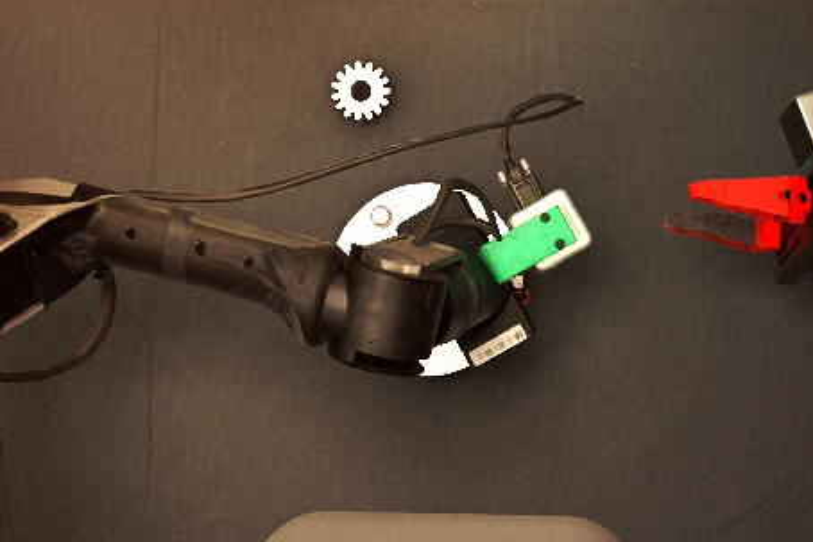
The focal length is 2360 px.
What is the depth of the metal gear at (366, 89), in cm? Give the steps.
Real size ≈ 4.1 cm
Edge pixels: (336, 104), (388, 79)
Size in pixels = √((388 - 336)² + (104 - 79)²) = 58 px
Depth = focal length · real size / size in pixels = 2360 · 4.1 / 58 = 166.8 cm
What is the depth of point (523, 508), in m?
1.679
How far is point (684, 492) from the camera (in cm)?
167.6
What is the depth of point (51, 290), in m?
1.448
